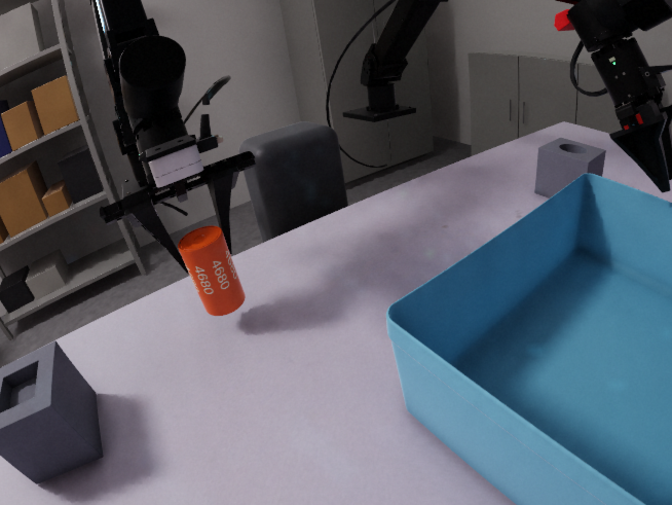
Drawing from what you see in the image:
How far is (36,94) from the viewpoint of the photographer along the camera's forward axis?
1.31 metres

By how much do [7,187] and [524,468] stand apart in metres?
2.25

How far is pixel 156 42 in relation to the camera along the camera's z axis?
0.28m

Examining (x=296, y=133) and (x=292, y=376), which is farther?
(x=296, y=133)

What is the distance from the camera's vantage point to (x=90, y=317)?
170.6 cm

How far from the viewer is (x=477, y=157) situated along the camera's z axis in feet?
2.34

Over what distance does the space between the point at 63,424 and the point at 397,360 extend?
0.28 m

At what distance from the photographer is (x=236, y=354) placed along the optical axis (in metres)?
0.36

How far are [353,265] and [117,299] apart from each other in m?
1.85

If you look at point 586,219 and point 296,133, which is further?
point 296,133

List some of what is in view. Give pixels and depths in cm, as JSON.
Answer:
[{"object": "orange cylinder", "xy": [199, 247], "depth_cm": 32.5}]

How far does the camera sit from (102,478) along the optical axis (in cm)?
23.7

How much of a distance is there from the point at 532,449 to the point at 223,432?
0.24m

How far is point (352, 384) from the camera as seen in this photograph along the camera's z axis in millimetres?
307

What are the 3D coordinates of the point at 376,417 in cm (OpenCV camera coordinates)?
(3.2, 13.1, 27.5)

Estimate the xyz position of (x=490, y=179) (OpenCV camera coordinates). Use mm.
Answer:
(276, -131, 615)

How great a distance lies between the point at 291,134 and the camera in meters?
0.67

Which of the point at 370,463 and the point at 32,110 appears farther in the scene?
the point at 32,110
